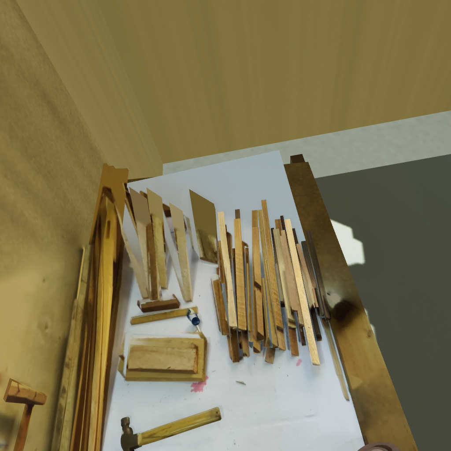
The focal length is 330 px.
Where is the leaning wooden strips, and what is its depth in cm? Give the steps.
Location: (155, 223)
Endpoints: (139, 244), (164, 240)
Apparent span = √((164 - 139)² + (244 - 240)²) = 25 px
Real span ≈ 8.1 cm
Depth = focal length · real span / apparent span = 330 · 8.1 / 25 = 106.9 cm
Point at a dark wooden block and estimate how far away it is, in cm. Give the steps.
Location: (171, 305)
Endpoints: (141, 307), (177, 303)
Apparent span = √((177 - 141)² + (307 - 303)²) = 36 px
Real span ≈ 11.6 cm
Depth = focal length · real span / apparent span = 330 · 11.6 / 36 = 106.3 cm
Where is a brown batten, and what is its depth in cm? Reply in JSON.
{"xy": [264, 254], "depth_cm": 107.7}
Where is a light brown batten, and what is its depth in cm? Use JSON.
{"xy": [239, 292], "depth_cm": 100.8}
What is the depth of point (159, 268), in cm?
109.3
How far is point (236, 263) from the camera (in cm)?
107.1
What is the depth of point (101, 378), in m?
0.924
